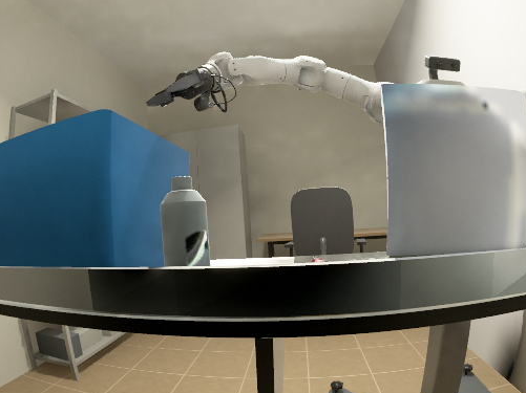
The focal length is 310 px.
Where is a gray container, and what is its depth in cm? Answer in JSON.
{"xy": [182, 210], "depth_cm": 37.9}
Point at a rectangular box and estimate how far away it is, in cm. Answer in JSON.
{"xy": [443, 200], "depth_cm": 27.0}
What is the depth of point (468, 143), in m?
0.249
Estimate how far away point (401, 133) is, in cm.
27.0
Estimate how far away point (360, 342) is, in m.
1.999
